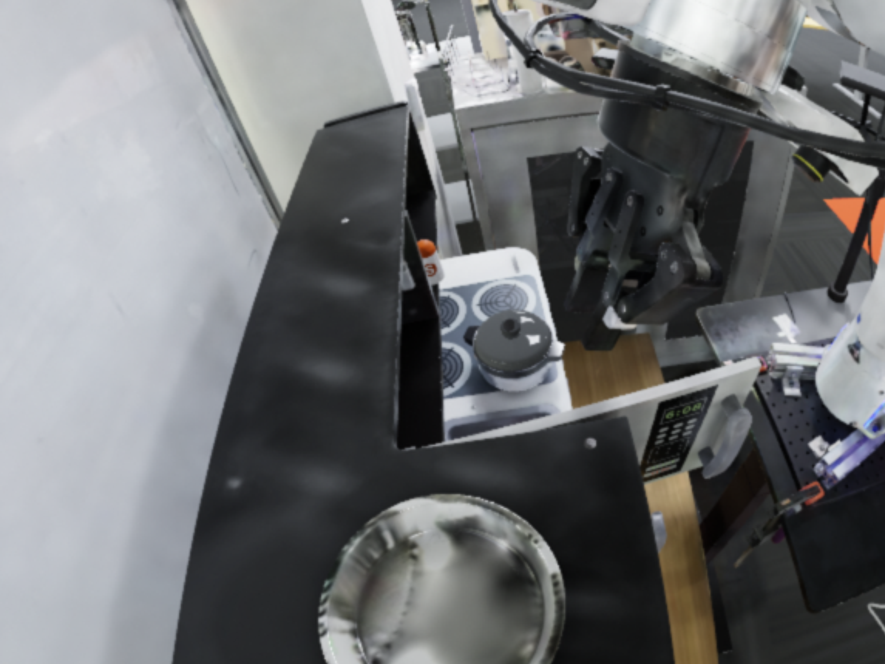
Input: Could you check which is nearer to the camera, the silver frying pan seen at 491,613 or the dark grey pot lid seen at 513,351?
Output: silver frying pan
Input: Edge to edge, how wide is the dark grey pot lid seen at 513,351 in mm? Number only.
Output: 117
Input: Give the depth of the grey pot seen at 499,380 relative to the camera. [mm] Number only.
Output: 737
